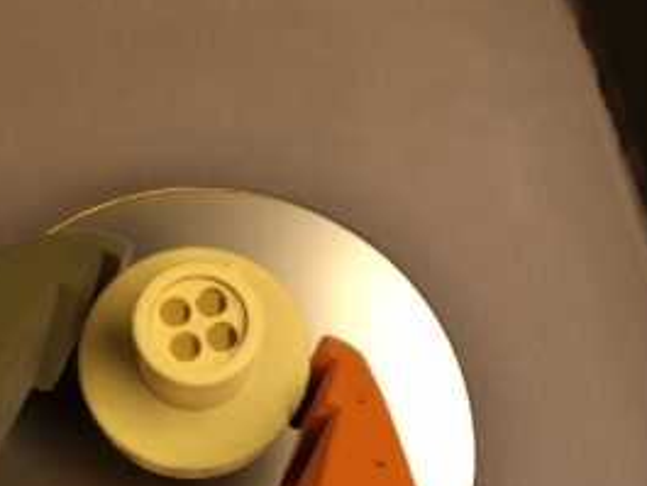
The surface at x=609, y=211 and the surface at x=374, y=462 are 9 centimeters apart.
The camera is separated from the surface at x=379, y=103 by 16 centimeters.
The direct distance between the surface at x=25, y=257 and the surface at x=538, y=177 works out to 9 centimeters.
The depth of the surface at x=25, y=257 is 10 centimeters.
